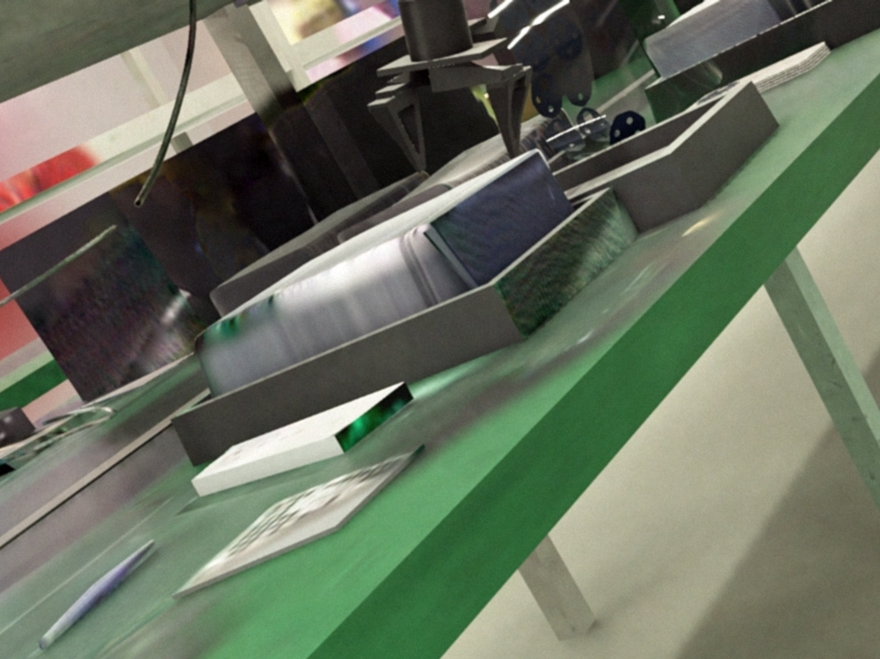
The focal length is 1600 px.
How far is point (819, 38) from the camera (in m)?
1.781
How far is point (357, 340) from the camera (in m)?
1.213
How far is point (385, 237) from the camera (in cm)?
123.5
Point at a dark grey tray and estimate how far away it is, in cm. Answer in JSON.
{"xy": [286, 401], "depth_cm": 126.7}
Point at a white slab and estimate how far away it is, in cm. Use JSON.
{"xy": [340, 433], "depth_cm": 108.7}
